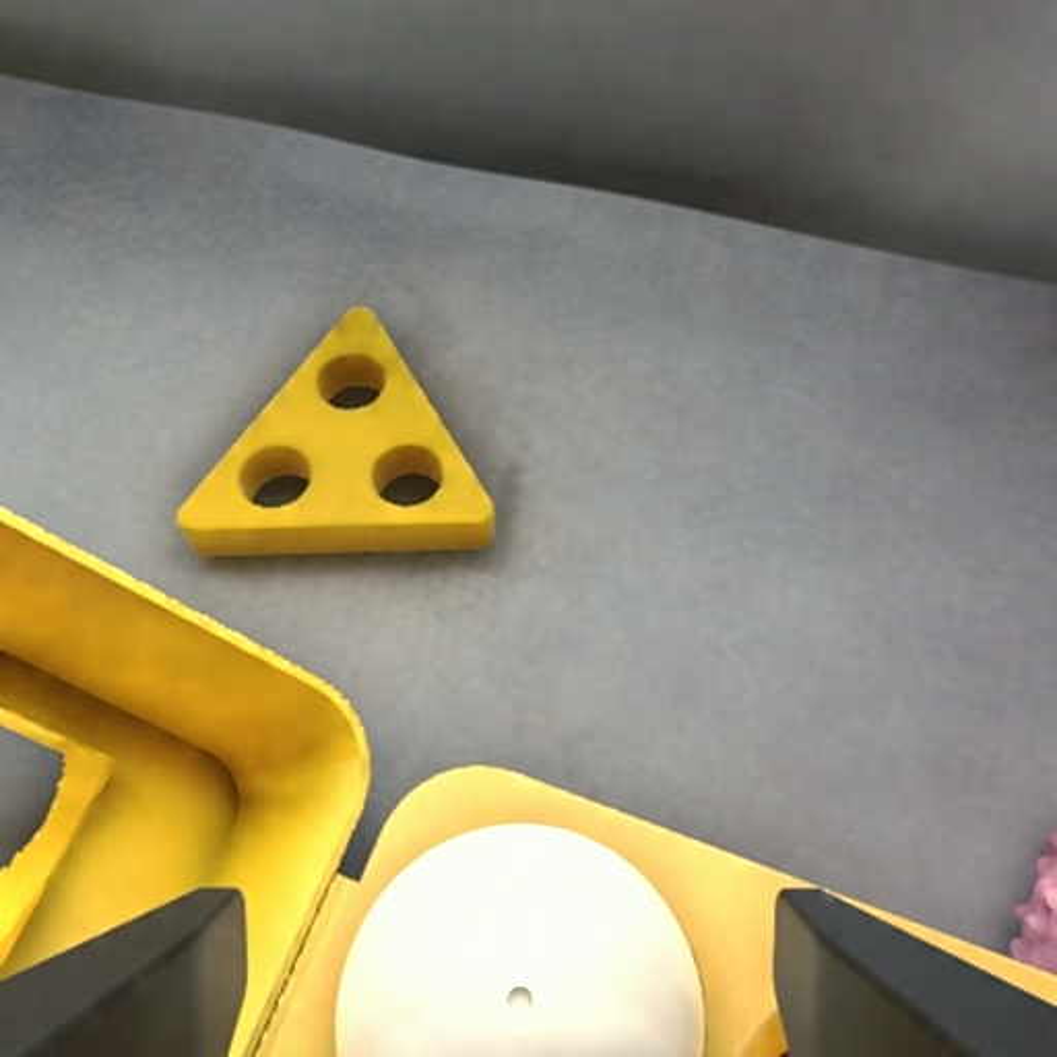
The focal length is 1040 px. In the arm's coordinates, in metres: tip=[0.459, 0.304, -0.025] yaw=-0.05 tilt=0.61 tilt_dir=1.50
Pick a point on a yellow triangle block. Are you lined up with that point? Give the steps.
Yellow triangle block: at (211, 517)
Spot straight below the gripper: (510, 985)
Gap right in the picture: about -0.050 m
Gap up in the picture: about 0.070 m
Picture right, in the arm's axes = (cos(yaw), sin(yaw)) = (cos(-0.05), sin(-0.05)) = (0.999, -0.050)
Picture up, in the arm's axes = (-sin(yaw), cos(yaw)) = (0.050, 0.999)
Move = gap right * picture right + gap up * picture up = -0.050 * (0.999, -0.050) + 0.070 * (0.050, 0.999) = (-0.046, 0.072) m
Target = tip + move = (0.459, 0.304) + (-0.046, 0.072) = (0.413, 0.376) m
Distance to move = sqrt((-0.046)^2 + 0.072^2) = 0.085 m
Lined up (within 0.02 m)? 0.085 >= 0.02, so no
